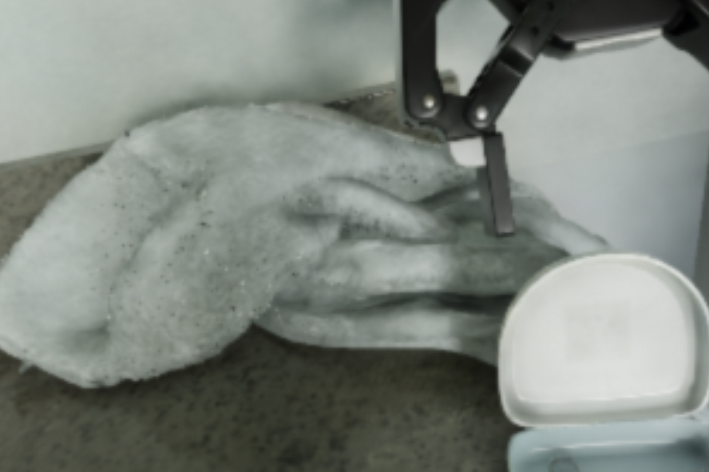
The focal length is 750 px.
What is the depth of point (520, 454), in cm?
30.1
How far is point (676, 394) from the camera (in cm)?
29.9
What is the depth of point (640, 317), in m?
0.29
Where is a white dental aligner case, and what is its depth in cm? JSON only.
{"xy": [604, 365], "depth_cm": 29.9}
